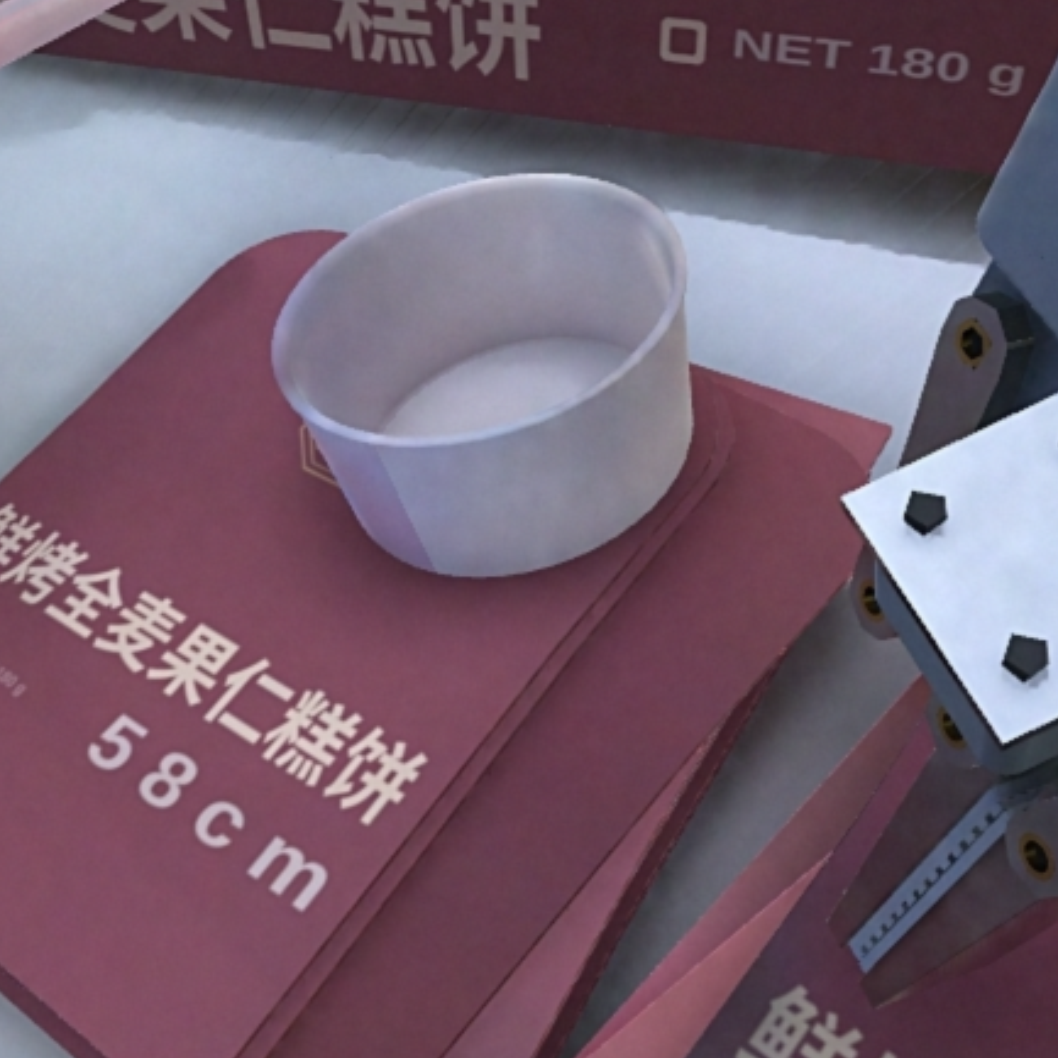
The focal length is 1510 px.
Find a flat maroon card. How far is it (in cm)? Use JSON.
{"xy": [766, 577], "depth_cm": 32.4}
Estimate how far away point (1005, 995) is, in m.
0.269
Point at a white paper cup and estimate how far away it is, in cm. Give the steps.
Position in the image: (509, 443)
Endpoints: (327, 461), (686, 282)
Apparent size = √((686 − 327)² + (461 − 282)²) = 401 px
Physical size ≈ 8.2 cm
Distance = focal length × physical size / apparent size = 1510 × 8.2 / 401 = 30.9 cm
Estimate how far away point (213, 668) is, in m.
0.333
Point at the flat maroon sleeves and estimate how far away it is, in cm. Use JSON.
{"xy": [243, 746], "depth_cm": 31.9}
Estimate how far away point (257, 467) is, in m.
0.370
